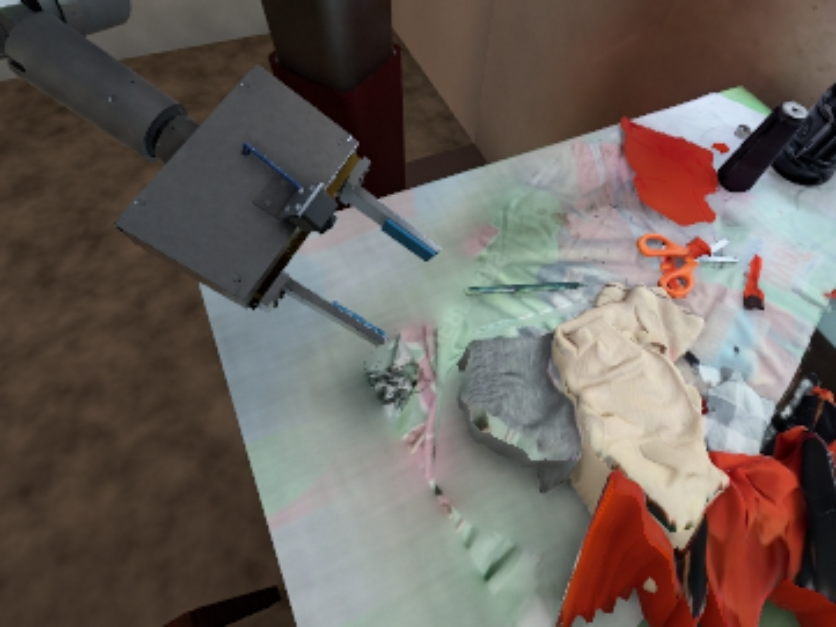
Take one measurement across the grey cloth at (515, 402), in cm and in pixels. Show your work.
Physical size ~ 15.5 cm
Edges: (495, 335), (543, 492)
Size in the image = sqrt((543 - 495)**2 + (492 - 335)**2) = 164 px
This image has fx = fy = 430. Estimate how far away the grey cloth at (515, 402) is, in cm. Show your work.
Distance = focal length * physical size / size in the image = 430 * 15.5 / 164 = 40.6 cm
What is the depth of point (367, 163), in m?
0.32
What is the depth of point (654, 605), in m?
0.34
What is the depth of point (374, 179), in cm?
71.1
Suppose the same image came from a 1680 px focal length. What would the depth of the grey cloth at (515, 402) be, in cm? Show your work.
Distance = focal length * physical size / size in the image = 1680 * 15.5 / 164 = 158.8 cm
